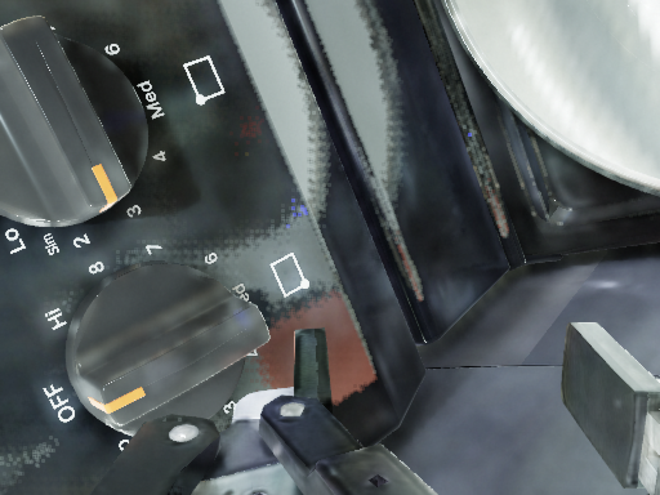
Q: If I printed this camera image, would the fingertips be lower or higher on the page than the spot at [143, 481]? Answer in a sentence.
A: The fingertips are higher in the camera image.
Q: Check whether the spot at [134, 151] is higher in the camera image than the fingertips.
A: Yes.
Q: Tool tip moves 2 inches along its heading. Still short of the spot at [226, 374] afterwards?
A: No.
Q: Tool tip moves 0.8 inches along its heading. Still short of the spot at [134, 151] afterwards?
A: Yes.
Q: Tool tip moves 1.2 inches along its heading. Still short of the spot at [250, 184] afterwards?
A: Yes.
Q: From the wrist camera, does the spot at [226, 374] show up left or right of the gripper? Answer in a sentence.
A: The side of the gripper that the spot at [226, 374] is on is the left.
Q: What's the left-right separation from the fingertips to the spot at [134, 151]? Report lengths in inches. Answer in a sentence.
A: The TCP must translate sideways to align with the spot at [134, 151], by 3.3 inches left.
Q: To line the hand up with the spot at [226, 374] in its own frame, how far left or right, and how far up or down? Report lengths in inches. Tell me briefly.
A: Shift 2.3 inches left and 0.9 inches down.
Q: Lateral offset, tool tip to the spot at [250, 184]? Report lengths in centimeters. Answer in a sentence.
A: The arm's lateral step to align the jaws with the spot at [250, 184] is 5.2 centimeters left.
